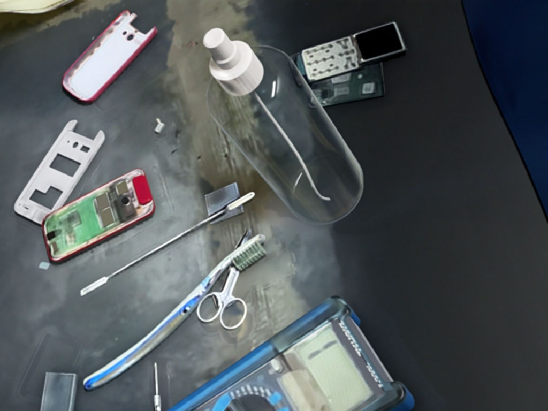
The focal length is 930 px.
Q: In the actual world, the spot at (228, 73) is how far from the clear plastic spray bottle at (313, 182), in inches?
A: 5.1 inches
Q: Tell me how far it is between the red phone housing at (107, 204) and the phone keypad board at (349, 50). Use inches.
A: 10.2 inches
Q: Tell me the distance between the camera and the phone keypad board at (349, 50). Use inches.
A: 32.6 inches
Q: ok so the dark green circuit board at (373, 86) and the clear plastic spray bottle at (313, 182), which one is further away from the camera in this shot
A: the dark green circuit board
